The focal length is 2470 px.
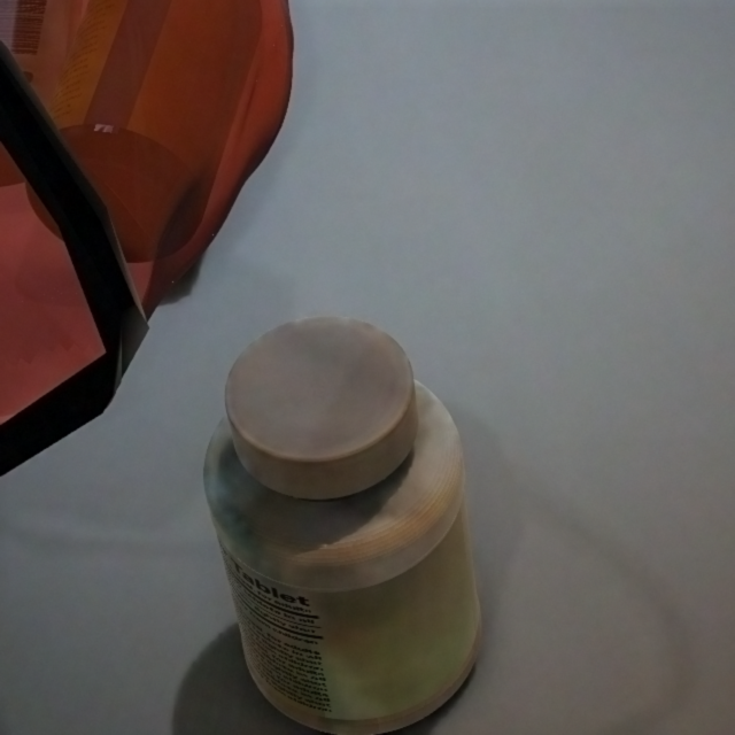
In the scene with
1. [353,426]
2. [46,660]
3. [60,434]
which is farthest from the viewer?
[46,660]

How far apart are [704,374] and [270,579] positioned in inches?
6.01

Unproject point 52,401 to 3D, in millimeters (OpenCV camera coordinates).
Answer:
(-29, 3, 228)

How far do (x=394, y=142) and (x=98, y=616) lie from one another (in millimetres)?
170

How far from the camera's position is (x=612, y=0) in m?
0.716

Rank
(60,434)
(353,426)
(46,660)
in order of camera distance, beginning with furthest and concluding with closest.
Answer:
(46,660) > (353,426) > (60,434)

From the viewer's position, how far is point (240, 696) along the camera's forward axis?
57.4 cm

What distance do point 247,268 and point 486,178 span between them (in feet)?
0.231

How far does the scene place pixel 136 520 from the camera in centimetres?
61.0

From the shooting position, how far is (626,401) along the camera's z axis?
619mm

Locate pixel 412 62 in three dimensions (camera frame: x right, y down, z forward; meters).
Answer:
(0.013, -0.087, 0.707)

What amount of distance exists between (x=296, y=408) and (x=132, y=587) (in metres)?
0.110

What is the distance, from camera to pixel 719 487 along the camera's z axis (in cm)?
59.9

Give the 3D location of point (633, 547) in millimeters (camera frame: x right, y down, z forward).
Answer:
(63, 43, 590)

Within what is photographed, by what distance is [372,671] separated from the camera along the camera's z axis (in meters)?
0.541

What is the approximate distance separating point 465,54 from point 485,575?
18.2cm

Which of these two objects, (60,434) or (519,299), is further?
(519,299)

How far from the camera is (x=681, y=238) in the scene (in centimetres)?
65.3

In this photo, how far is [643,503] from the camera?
1.963 ft

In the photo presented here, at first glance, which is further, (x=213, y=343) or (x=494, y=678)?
(x=213, y=343)

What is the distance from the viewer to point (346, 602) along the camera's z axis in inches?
20.48

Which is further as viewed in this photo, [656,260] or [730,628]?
[656,260]

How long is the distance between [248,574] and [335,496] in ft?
0.107
